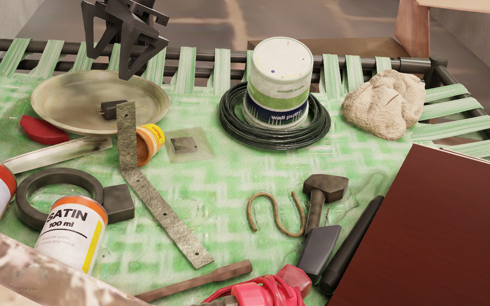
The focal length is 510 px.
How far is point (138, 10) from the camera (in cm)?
66.0
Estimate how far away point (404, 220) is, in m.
0.63
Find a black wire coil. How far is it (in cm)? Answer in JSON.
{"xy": [281, 144], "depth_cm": 80.3}
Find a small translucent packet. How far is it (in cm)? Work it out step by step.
Position in the image: (197, 147)
Edge pixels: (165, 148), (208, 142)
Size in pixels = √((208 - 165)² + (148 - 142)²) = 43 px
Physical size ≈ 6.9 cm
Distance from the camera = focal length · physical size / size in pixels = 510 · 6.9 / 43 = 81.8 cm
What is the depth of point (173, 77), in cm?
98.6
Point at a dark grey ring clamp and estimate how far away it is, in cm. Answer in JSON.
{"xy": [107, 198], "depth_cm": 67.4}
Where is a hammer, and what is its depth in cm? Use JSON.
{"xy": [329, 191], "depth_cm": 70.0}
